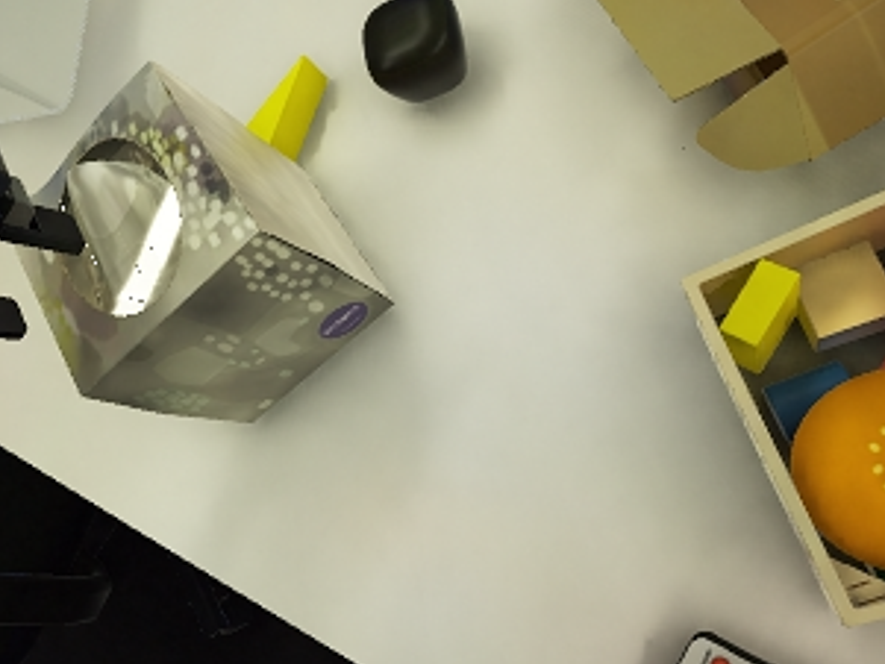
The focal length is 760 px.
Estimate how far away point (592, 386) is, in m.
0.361
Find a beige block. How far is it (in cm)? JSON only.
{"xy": [854, 298], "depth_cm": 28.9}
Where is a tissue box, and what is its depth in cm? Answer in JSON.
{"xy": [177, 262], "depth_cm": 31.9}
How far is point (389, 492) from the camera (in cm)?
40.0
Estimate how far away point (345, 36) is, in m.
0.468
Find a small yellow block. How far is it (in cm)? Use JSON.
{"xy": [751, 348], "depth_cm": 28.2}
